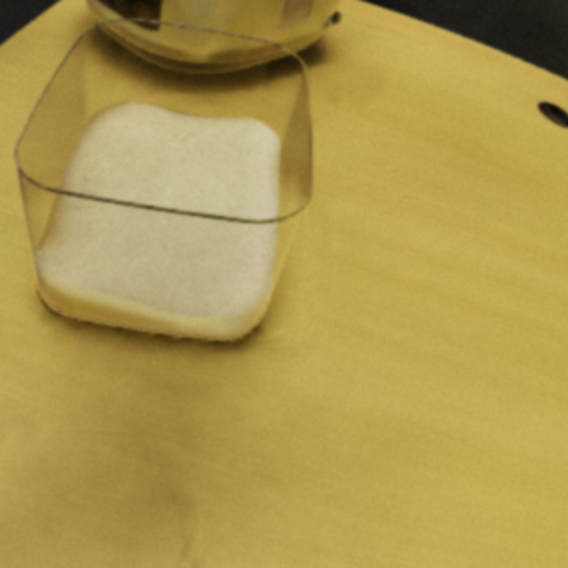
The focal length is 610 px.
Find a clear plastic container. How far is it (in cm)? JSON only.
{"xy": [199, 300], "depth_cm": 34.6}
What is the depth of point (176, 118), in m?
0.465
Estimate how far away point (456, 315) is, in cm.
44.7
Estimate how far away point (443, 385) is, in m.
0.402
